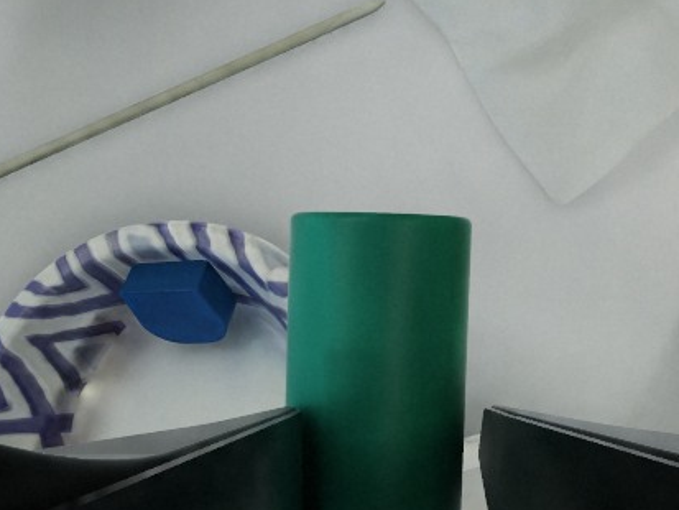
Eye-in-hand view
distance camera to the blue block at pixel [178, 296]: 0.213 meters
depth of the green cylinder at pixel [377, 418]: 0.085 meters
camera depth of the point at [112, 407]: 0.249 meters
